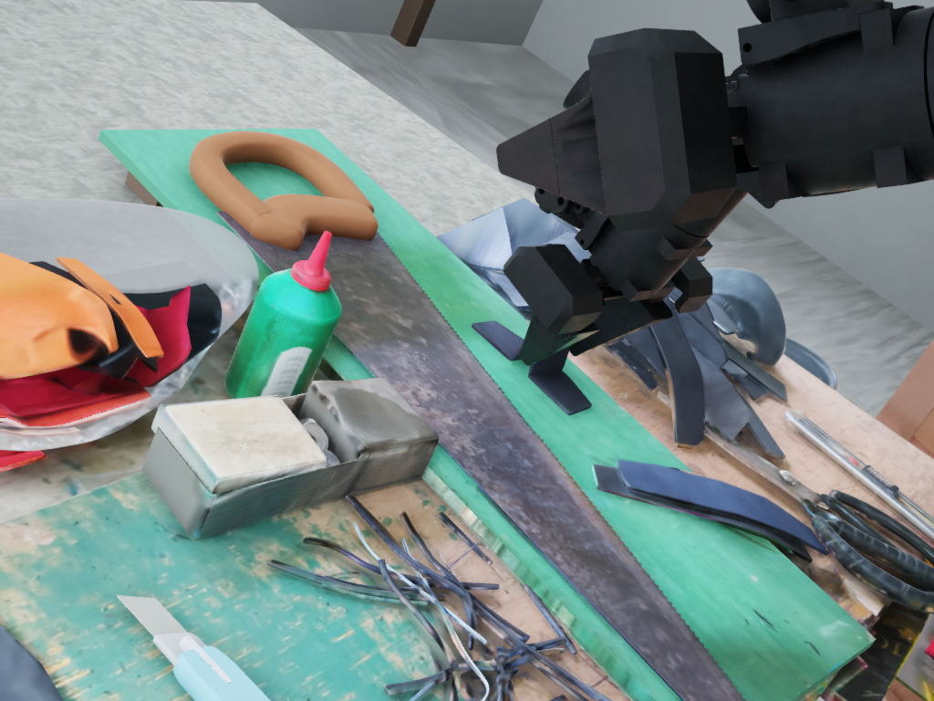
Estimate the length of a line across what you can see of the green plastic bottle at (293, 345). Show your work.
True size ≈ 5.2 cm
Endpoints: (244, 326), (322, 357)
Size in the image = √((322 − 244)² + (357 − 326)²) = 84 px
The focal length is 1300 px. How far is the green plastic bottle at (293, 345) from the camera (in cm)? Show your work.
Distance = focal length × true size / size in the image = 1300 × 5.2 / 84 = 80.5 cm
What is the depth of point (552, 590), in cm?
75.1
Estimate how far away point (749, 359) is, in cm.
116.6
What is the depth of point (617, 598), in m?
0.766
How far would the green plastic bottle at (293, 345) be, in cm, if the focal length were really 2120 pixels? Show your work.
Distance = focal length × true size / size in the image = 2120 × 5.2 / 84 = 131.2 cm
